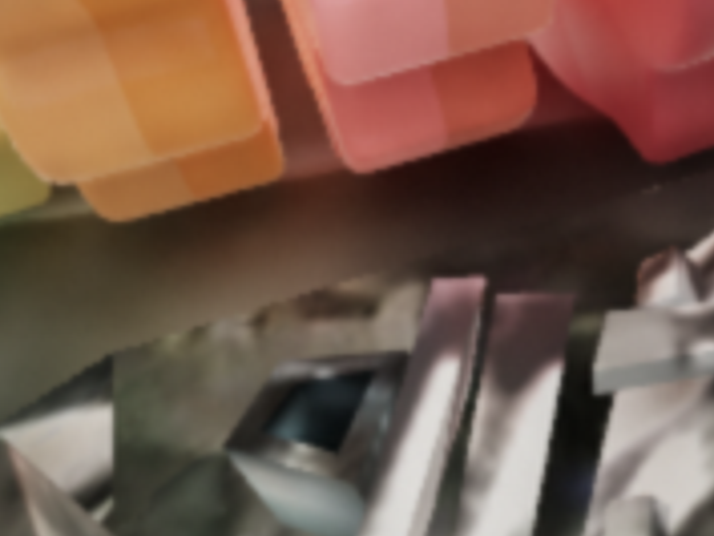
Estimate the distance between the camera and the pink wavy-edged block at (x=429, y=38). I need it in cm. approx. 11.1 centimetres
Estimate the distance between the camera and the surface at (x=506, y=259). I need it in cm. approx. 13.2 centimetres
Estimate the distance between the camera and the surface at (x=139, y=22). I need it in cm. approx. 11.5 centimetres
Estimate the distance between the camera and the surface at (x=211, y=70). I need it in cm. approx. 11.7 centimetres
Estimate the distance between the camera and the surface at (x=127, y=159). I need it in cm. approx. 12.4 centimetres
Estimate the distance between the camera and the surface at (x=114, y=437). I need it in cm. approx. 13.1 centimetres
Find the distance between the surface at (x=127, y=159) and the pink wavy-edged block at (x=429, y=38). I need it in cm. approx. 4.3 centimetres
